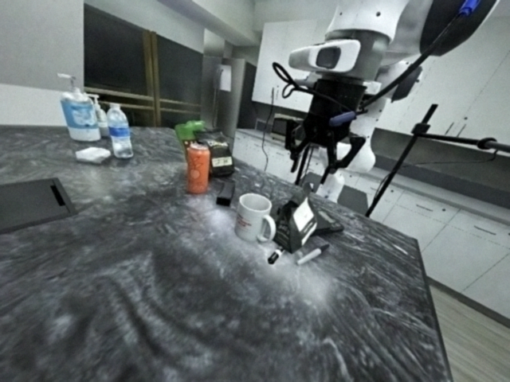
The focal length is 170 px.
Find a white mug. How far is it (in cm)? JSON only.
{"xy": [246, 220], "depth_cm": 39.8}
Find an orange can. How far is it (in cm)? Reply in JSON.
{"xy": [198, 171], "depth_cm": 53.0}
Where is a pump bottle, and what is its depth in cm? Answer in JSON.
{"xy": [80, 118], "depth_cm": 73.1}
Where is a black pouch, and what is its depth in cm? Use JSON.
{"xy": [294, 220], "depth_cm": 38.5}
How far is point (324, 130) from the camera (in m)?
0.302
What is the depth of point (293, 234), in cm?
38.2
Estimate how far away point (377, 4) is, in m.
0.196
